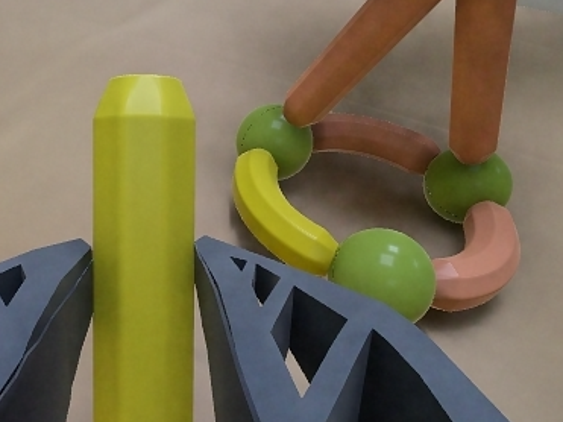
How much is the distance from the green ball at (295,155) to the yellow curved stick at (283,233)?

53mm

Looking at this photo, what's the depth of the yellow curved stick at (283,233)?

197mm

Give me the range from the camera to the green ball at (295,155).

239mm

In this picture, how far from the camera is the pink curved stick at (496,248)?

218mm

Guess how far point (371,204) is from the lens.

263mm

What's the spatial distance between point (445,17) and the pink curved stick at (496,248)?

352mm

